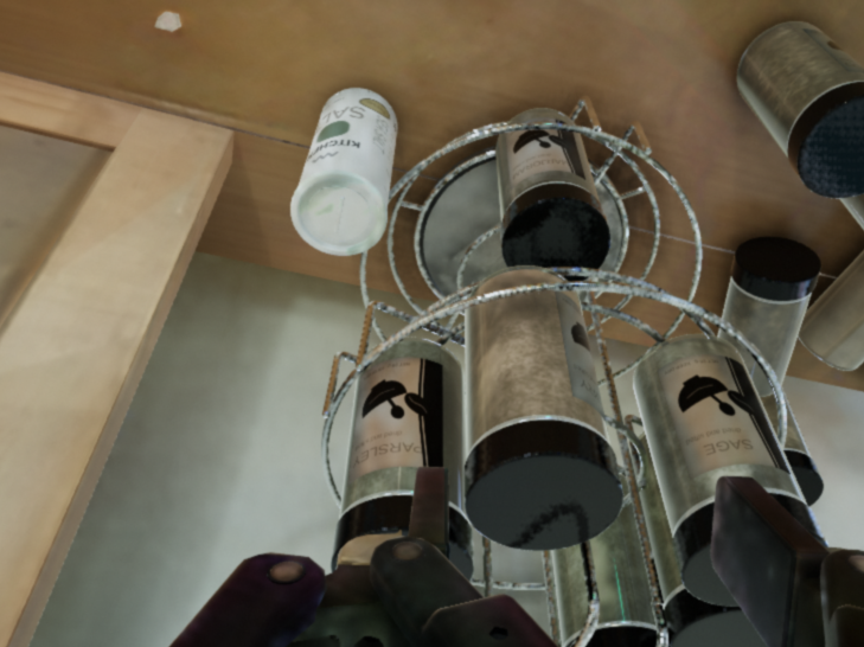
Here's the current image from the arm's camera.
Nearest to the fingers out of the spot at pixel (x=692, y=380) and the white patterned shaker? Answer in a sentence.
The spot at pixel (x=692, y=380) is the nearer one.
I need to line up with the spot at pixel (x=775, y=448). How far sideways? Tell me briefly.
Approximately 3.1 inches right.
What distance lies between the spot at pixel (x=734, y=620) and the tips of the gripper? Tell me briefly.
Around 4.6 inches, I'd say.
Project the fingertip-to-spot at pixel (x=775, y=448) vector onto the approach axis: how long is it? Tell me briefly.
Approx. 2.8 inches.
